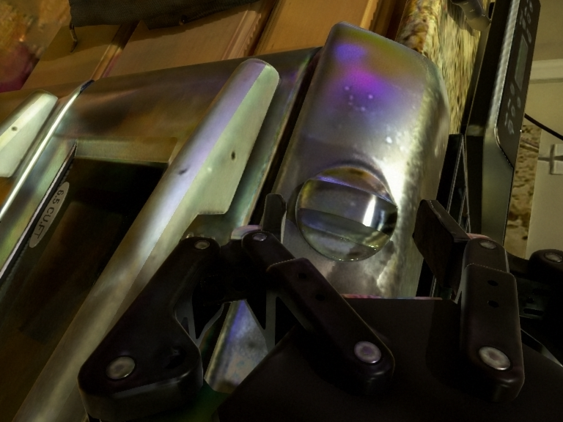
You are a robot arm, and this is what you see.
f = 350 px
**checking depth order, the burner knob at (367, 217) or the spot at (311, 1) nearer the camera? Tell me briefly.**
That's the burner knob at (367, 217).

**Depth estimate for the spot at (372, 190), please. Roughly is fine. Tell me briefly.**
Looks like 18 centimetres.

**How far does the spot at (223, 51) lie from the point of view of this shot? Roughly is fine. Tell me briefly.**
42 centimetres or so.

